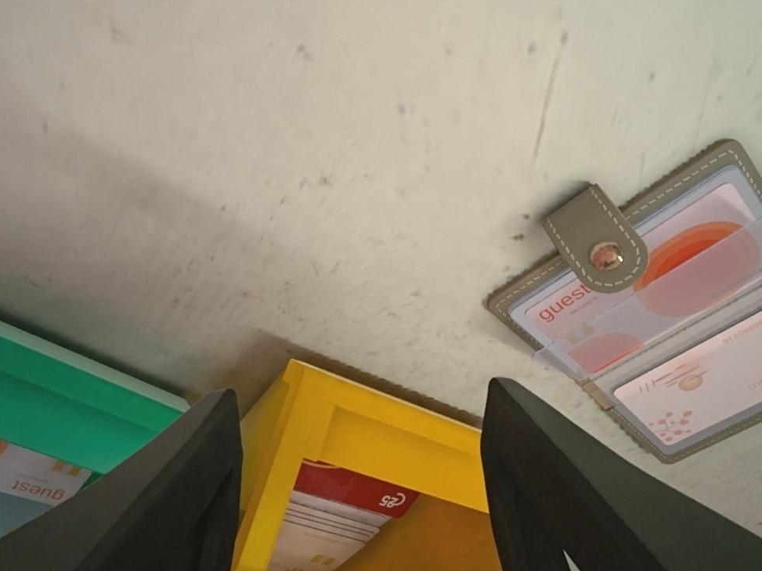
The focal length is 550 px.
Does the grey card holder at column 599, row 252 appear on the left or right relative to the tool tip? right
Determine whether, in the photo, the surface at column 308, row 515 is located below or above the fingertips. below
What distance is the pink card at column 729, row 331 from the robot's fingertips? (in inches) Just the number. 7.9
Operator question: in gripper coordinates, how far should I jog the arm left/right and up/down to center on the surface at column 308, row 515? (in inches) left by 1.0, down by 6.4
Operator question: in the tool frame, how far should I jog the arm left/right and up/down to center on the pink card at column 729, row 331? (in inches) right by 6.1, down by 2.2
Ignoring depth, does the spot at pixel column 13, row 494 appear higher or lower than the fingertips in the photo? lower
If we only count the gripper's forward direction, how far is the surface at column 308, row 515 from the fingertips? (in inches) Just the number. 4.7
